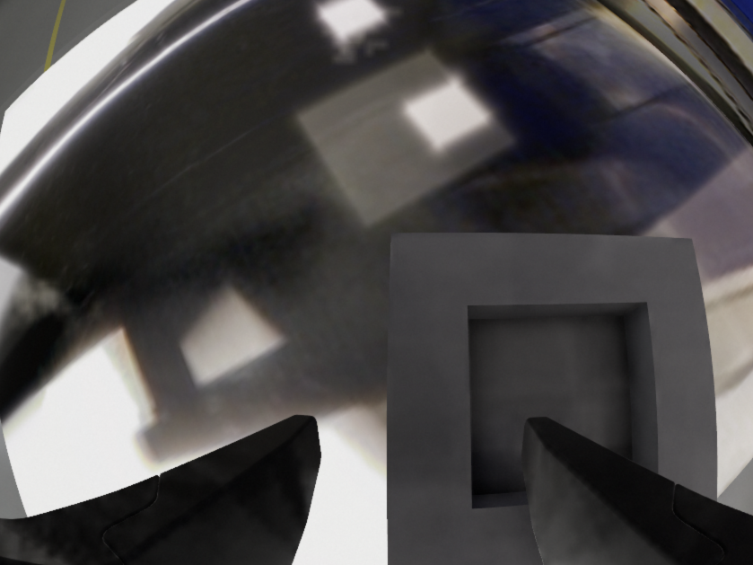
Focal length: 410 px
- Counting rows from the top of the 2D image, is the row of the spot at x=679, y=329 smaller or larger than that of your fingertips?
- smaller
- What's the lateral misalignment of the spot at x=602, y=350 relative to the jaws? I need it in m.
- right 0.053 m
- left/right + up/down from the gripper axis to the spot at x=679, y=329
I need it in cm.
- right 7.1 cm, up 1.4 cm
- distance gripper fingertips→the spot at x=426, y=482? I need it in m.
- 0.022 m
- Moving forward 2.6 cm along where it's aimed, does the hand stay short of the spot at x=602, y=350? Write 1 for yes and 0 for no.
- 1
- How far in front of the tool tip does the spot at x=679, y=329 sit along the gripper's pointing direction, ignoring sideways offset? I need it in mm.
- 28 mm
